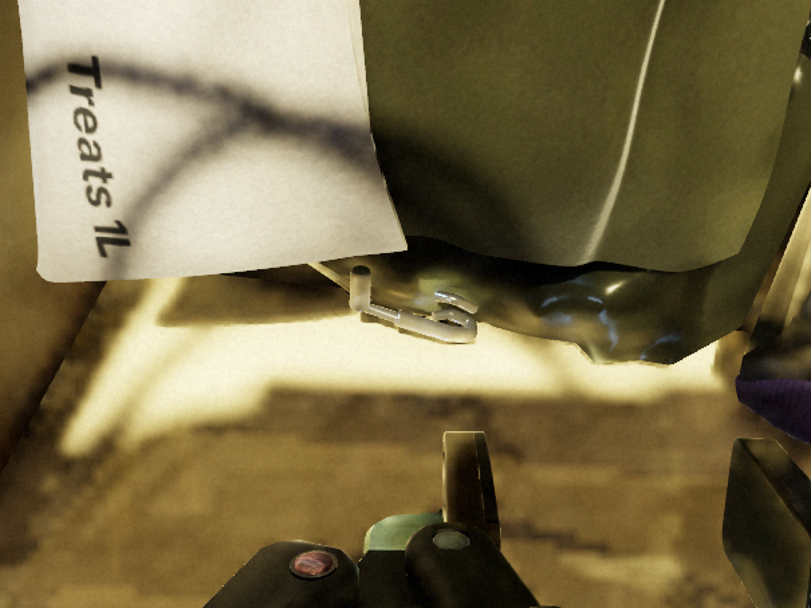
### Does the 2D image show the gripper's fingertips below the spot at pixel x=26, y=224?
yes

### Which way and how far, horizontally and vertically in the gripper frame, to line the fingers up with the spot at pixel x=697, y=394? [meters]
0.042m to the right, then 0.017m down

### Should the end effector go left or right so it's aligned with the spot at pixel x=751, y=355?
right

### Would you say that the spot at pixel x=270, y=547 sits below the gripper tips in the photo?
yes

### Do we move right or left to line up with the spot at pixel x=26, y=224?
left

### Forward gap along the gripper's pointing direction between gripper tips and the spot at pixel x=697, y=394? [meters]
0.089m

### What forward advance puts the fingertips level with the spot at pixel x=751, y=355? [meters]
0.063m

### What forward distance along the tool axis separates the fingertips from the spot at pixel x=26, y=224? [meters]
0.047m

